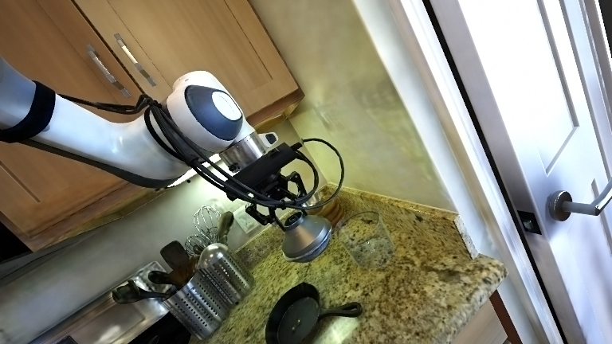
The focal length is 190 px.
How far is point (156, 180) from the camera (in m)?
0.269
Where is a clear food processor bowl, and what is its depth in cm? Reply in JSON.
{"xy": [365, 225], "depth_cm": 56.6}
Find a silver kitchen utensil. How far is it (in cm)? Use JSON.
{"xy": [209, 254], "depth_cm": 55.8}
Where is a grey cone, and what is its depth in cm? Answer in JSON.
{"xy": [295, 248], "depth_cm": 40.2}
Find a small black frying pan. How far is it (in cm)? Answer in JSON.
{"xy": [299, 313], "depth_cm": 47.6}
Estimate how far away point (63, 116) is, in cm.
19.3
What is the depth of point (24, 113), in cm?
16.6
